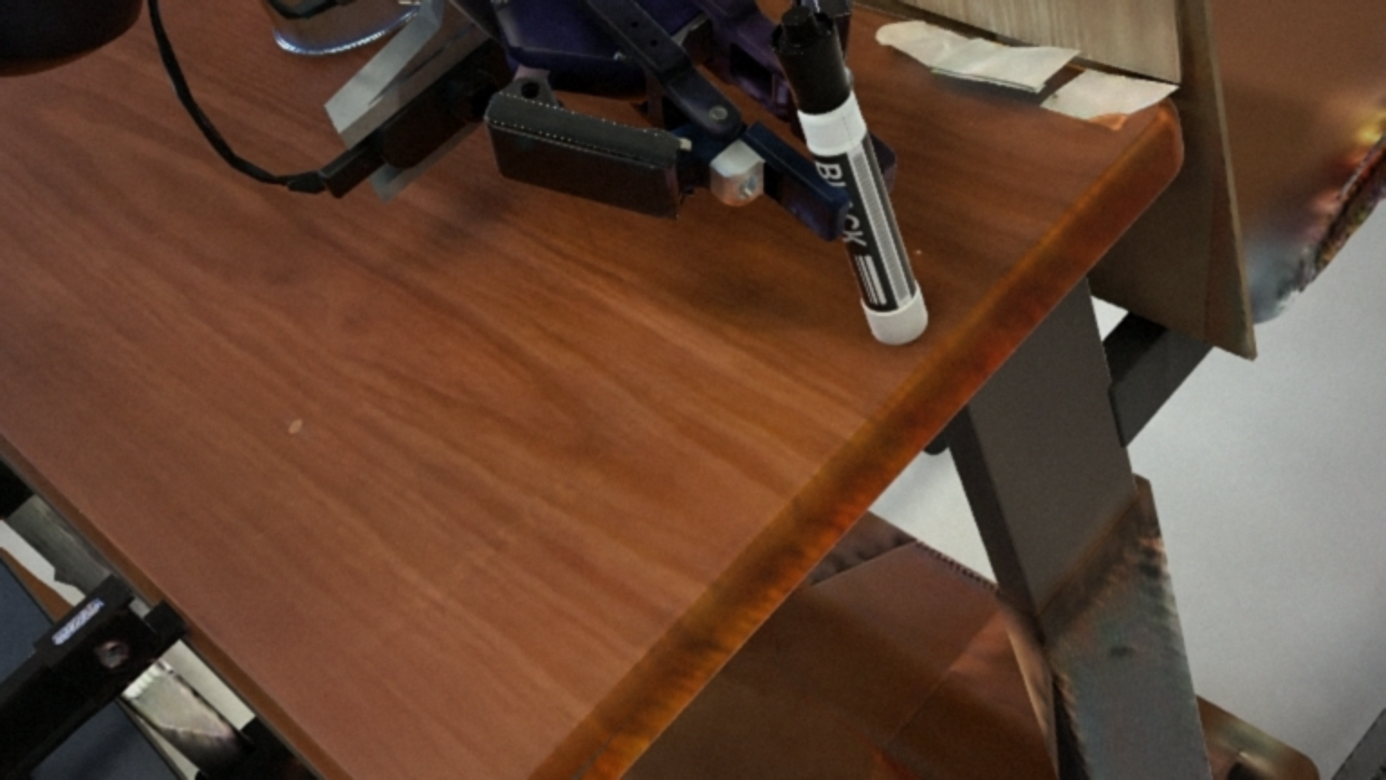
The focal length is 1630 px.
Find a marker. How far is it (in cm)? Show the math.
Pixel: (890, 264)
Edges: (842, 229), (892, 213)
Span in pixels = sqrt((892 - 842)^2 + (229 - 213)^2) = 52 px
Physical span ≈ 1.5 cm
Depth = focal length * physical span / span in pixels = 1630 * 1.5 / 52 = 47.0 cm
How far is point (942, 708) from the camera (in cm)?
122.3
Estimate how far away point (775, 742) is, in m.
1.25
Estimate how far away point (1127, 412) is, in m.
0.67
